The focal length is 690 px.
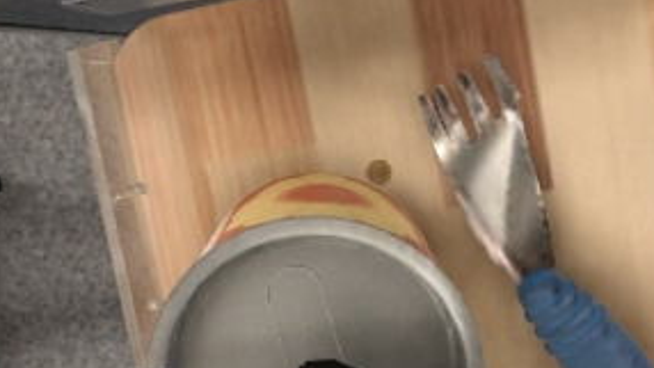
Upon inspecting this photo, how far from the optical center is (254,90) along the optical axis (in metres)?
0.18

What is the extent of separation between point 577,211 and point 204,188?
102mm

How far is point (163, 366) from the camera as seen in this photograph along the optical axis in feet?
0.46

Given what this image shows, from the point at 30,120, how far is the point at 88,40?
11.4cm

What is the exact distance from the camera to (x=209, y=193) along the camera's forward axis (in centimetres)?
18.9

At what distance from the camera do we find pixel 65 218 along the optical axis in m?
0.81

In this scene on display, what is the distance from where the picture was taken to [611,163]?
18.9 centimetres

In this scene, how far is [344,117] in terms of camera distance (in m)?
0.19

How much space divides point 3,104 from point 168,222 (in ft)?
2.24

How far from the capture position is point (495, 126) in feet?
0.60

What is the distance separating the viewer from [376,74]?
0.18 metres

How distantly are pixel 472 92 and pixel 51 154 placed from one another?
0.71 meters

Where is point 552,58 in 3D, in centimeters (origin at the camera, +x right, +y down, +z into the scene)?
(6.0, -3.4, 18.3)

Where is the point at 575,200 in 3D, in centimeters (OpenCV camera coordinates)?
(6.8, 0.4, 19.0)

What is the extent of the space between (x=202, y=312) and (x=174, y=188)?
54 millimetres

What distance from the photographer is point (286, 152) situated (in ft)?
0.61

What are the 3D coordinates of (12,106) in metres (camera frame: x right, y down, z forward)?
(-0.360, -0.090, 0.781)
